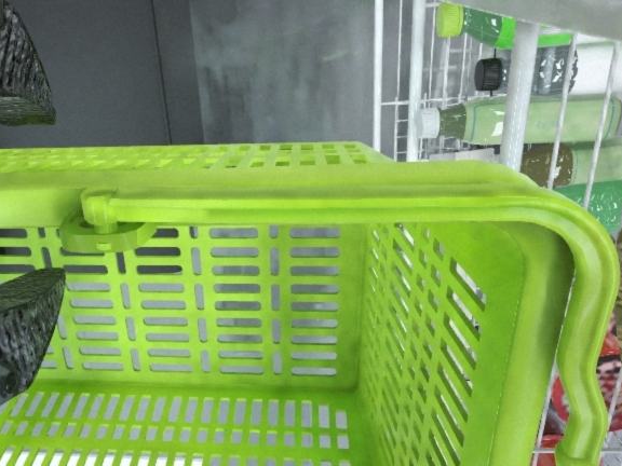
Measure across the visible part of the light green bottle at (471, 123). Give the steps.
Real span: about 4.5 cm
Edge pixels: (471, 99), (471, 143)
Span in the image = 143 - 99 = 44 px
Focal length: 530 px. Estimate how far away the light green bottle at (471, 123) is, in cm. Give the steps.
Depth = focal length * real span / span in the image = 530 * 4.5 / 44 = 54.2 cm
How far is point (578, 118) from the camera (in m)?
0.524
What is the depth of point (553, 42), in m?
0.492
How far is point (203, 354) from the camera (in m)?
1.234
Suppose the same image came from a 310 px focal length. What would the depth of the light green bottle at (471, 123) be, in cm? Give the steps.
Depth = focal length * real span / span in the image = 310 * 4.5 / 44 = 31.7 cm
